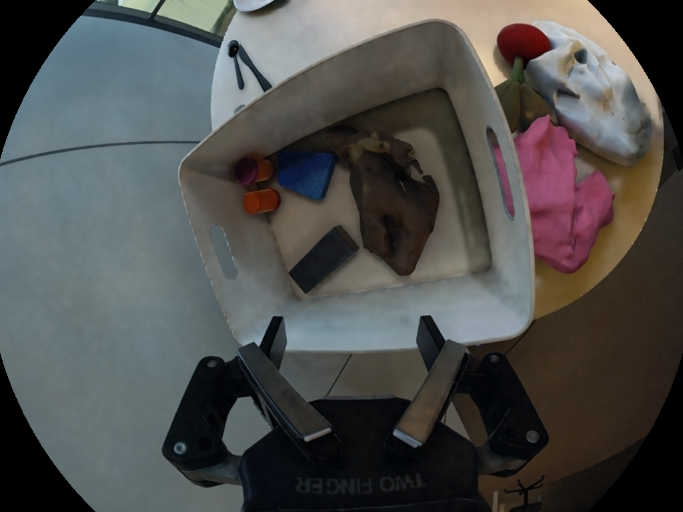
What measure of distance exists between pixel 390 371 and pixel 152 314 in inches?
41.11

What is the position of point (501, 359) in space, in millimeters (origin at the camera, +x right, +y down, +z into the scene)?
(78, 51, 94)

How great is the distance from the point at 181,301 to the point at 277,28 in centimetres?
62.4

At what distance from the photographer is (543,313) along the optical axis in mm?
294

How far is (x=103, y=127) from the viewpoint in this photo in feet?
1.296

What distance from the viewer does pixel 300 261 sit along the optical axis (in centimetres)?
40.0

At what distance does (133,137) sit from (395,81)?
75.2 centimetres

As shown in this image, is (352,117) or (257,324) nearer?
(352,117)

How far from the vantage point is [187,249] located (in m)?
0.554

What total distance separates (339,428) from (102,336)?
525 millimetres

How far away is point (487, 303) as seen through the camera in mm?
243

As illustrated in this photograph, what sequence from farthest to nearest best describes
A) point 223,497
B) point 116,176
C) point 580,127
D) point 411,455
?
point 116,176, point 223,497, point 580,127, point 411,455

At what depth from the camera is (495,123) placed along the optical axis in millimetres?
150

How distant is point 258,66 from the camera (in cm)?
35.3

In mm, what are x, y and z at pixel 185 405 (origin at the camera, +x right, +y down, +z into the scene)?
(-62, 59, 70)

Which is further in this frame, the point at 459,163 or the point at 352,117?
the point at 352,117

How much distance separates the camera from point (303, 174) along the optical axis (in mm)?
362
